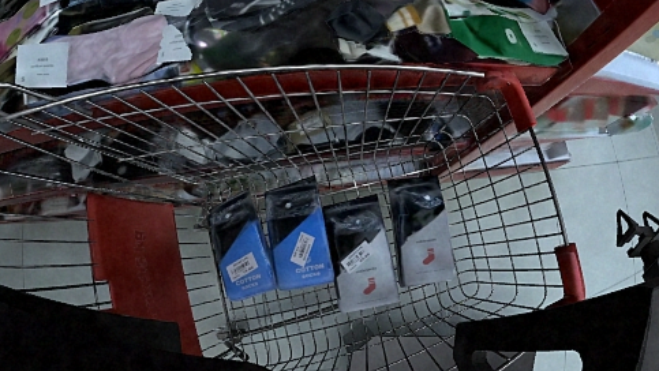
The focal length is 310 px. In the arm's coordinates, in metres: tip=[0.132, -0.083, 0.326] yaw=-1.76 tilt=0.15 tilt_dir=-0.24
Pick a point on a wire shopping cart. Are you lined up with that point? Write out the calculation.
Wire shopping cart: pixel (133, 257)
Spot straight below the gripper: (316, 276)
Gap right in the picture ≈ -0.252 m
Gap up in the picture ≈ 0.022 m
Picture right, in the arm's axes = (cos(yaw), sin(yaw)) = (cos(-1.76), sin(-1.76)) = (-0.188, -0.982)
Picture up, in the arm's axes = (-sin(yaw), cos(yaw)) = (0.982, -0.188)
Move = gap right × picture right + gap up × picture up = -0.252 × (-0.188, -0.982) + 0.022 × (0.982, -0.188) = (0.069, 0.243) m
Target = tip + move = (0.132, -0.083) + (0.069, 0.243) = (0.201, 0.160) m
Length of the move = √(0.069² + 0.243²) = 0.253 m
Lined up (within 0.02 m)? 0.253 ≥ 0.02, so no
